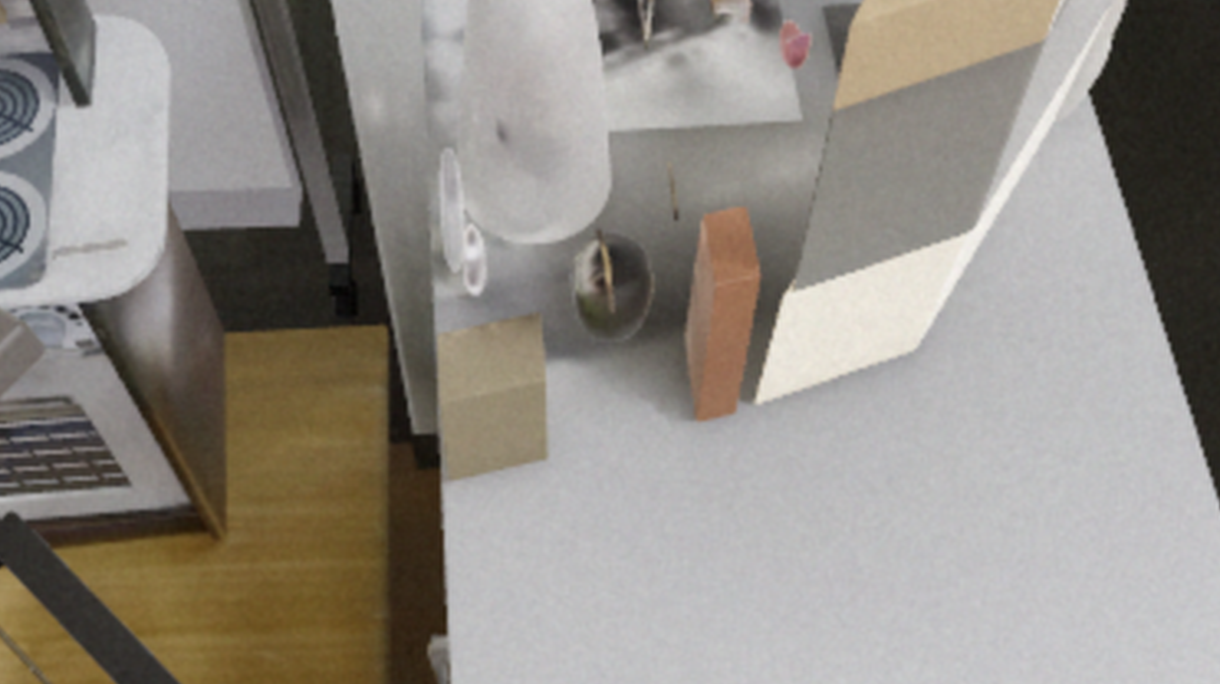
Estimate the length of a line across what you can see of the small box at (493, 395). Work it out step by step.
Real size ≈ 5.8 cm
Edges: (441, 401), (545, 391)
Size in pixels = √((545 - 441)² + (401 - 391)²) = 104 px
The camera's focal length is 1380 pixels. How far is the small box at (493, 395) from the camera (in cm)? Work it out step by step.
Depth = focal length · real size / size in pixels = 1380 · 5.8 / 104 = 77.0 cm
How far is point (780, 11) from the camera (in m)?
0.982
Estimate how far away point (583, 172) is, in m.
0.863
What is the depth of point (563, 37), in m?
0.786
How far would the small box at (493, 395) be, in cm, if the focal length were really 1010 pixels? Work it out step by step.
Depth = focal length · real size / size in pixels = 1010 · 5.8 / 104 = 56.3 cm
